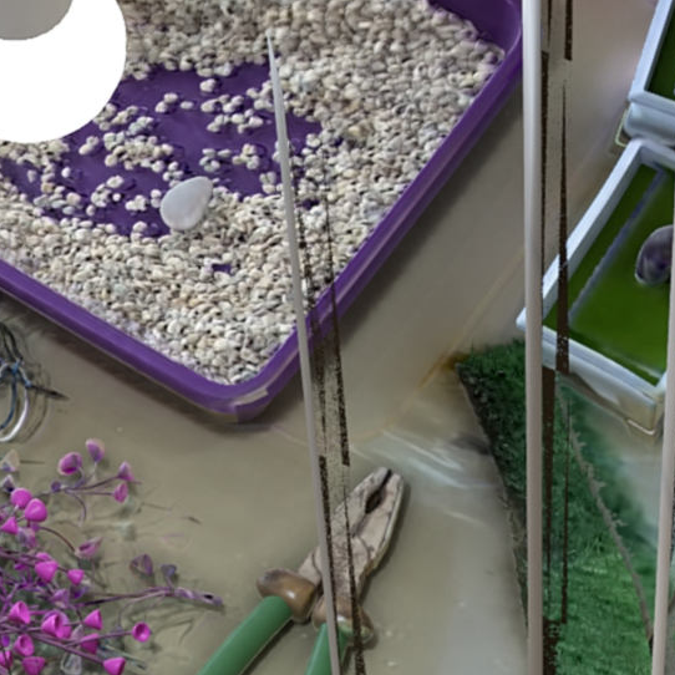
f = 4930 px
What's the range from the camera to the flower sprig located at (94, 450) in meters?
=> 2.11 m
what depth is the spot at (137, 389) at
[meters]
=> 2.15 m
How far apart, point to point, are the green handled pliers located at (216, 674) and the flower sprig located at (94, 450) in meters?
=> 0.12 m
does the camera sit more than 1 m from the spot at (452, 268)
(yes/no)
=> yes
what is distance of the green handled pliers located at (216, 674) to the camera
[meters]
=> 2.07 m
